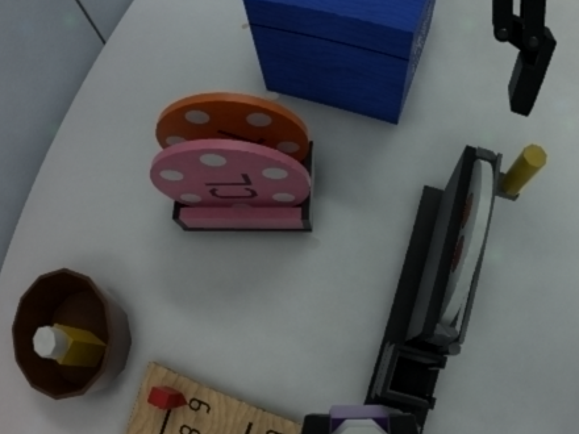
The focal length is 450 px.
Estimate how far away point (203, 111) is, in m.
0.249
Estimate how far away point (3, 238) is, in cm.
32.0
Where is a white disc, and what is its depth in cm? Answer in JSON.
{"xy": [455, 280], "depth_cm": 22.1}
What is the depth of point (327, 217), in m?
0.337
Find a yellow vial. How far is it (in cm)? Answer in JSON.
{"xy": [57, 347], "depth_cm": 23.8}
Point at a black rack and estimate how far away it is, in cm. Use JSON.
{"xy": [413, 304], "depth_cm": 31.2}
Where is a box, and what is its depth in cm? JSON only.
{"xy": [313, 44], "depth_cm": 29.3}
